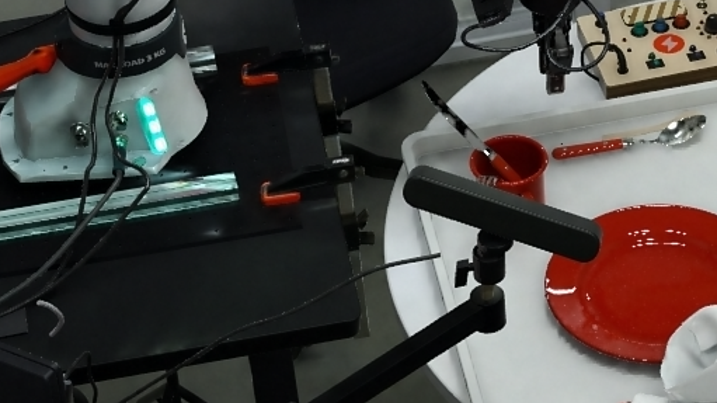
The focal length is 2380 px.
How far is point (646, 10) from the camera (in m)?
3.06
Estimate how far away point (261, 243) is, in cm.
245.2
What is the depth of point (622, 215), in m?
2.78
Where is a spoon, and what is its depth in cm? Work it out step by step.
Position in the image: (679, 129)
Edge pixels: (557, 160), (702, 125)
Size in pixels = √((702 - 557)² + (160 - 125)²) = 149 px
True size ≈ 18.1 cm
Distance = focal length × true size / size in pixels = 2380 × 18.1 / 149 = 289.1 cm
